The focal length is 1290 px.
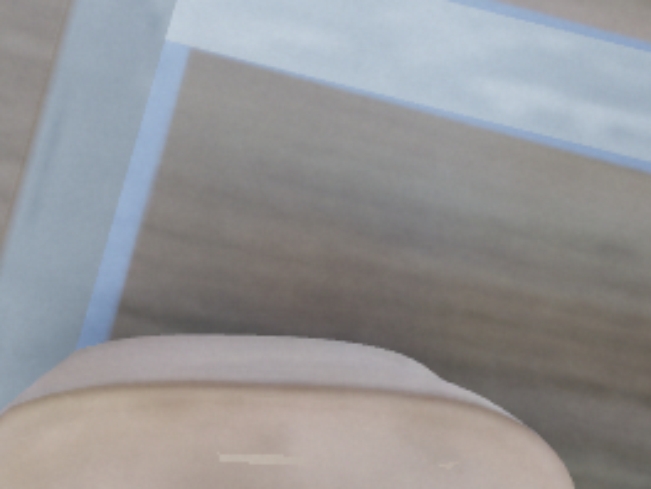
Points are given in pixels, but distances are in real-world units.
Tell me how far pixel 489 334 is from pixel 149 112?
0.064 metres

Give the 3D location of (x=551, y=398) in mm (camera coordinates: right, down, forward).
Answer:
(36, 25, 209)

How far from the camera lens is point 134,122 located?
0.660ft

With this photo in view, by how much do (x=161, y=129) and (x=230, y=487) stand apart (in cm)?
9.1

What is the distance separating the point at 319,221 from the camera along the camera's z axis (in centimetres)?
20.5

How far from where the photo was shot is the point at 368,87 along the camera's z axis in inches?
8.07

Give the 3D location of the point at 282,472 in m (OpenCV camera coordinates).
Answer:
(-0.004, 0.022, 0.123)

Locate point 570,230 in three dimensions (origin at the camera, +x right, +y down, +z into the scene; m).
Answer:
(0.038, -0.002, 0.209)

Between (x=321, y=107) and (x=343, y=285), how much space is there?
0.028m

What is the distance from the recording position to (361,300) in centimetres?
20.6

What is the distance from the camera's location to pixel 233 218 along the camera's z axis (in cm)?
20.3

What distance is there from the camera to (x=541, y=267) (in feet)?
0.684

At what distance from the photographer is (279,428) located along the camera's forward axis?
12.4 centimetres

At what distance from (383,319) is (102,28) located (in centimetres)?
6.4

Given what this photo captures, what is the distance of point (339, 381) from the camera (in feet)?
0.437

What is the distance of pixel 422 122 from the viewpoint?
20.6 centimetres
